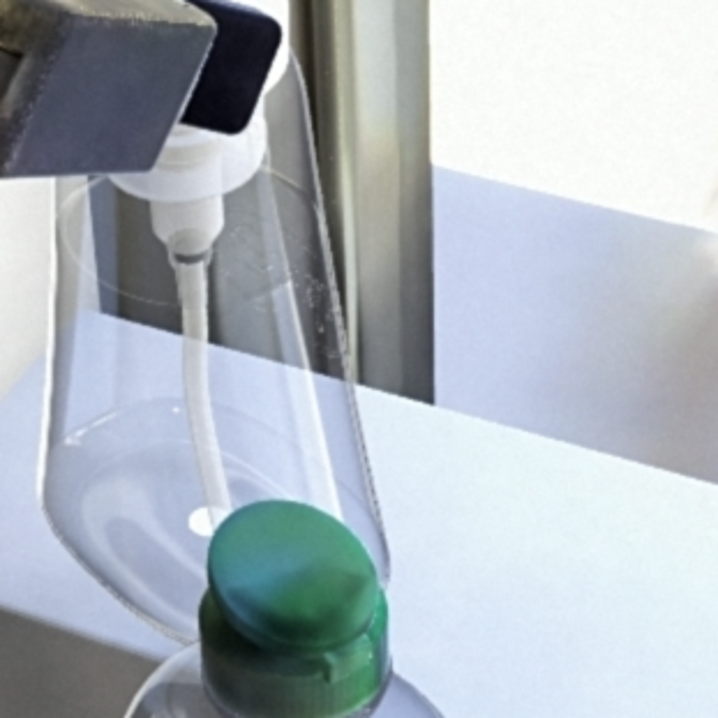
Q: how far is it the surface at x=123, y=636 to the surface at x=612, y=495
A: About 11.3 centimetres.
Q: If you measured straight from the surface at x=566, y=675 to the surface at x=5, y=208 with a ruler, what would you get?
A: Best guess: 16.6 centimetres.
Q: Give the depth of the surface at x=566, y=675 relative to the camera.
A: Approximately 60.9 centimetres.
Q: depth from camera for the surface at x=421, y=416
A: Roughly 67.6 centimetres from the viewpoint.
